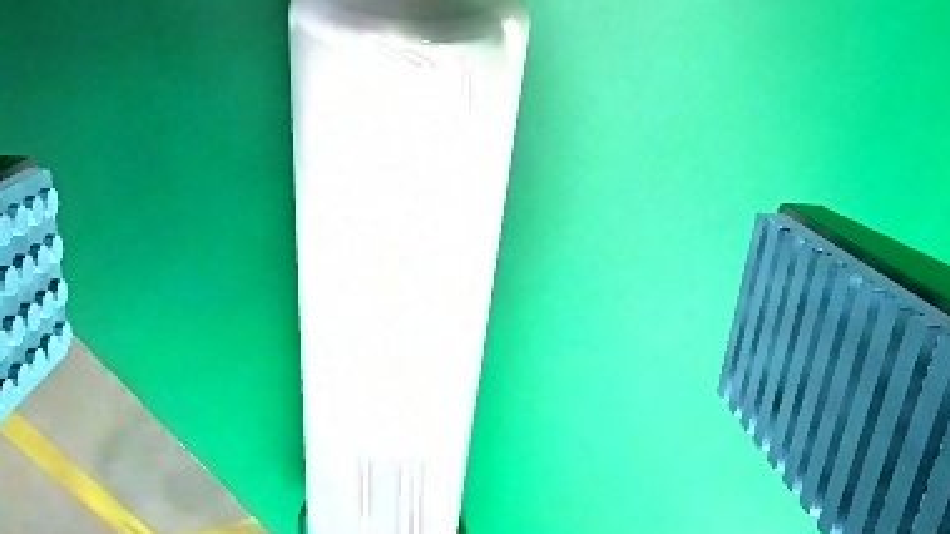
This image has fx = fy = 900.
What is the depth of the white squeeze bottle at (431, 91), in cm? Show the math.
Physical size ≈ 4.2 cm
Endpoints: (291, 91), (521, 91)
Apparent size = 521 - 291 = 230 px
Distance from the camera = focal length · physical size / apparent size = 900 · 4.2 / 230 = 16.4 cm
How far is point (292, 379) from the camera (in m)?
0.260
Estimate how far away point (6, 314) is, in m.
0.091
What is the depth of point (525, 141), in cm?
20.4
